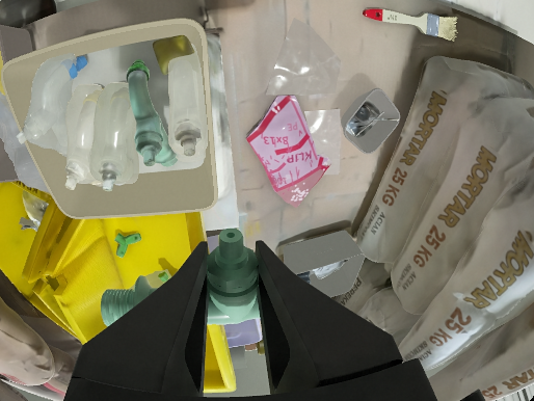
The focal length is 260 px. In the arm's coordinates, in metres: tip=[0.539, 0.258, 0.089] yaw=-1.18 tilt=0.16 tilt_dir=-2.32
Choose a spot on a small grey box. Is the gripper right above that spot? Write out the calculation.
Small grey box: at (382, 132)
Spot straight below the gripper: (215, 111)
Offset right in the image ≈ 0.262 m
Offset up in the image ≈ -0.059 m
Image right, in the arm's axes = (cos(yaw), sin(yaw)) = (cos(-1.18), sin(-1.18)) = (0.381, -0.925)
Image up, in the arm's axes = (-sin(yaw), cos(yaw)) = (0.925, 0.381)
Move = offset right * image right + offset up * image up = 0.262 * (0.381, -0.925) + (-0.059) * (0.925, 0.381) = (0.045, -0.265) m
New position = tip + move = (0.539, 0.258) + (0.045, -0.265) = (0.584, -0.007) m
Length of the move = sqrt(0.045^2 + (-0.265)^2) = 0.269 m
Lined up (within 0.02 m)? 0.269 >= 0.02, so no
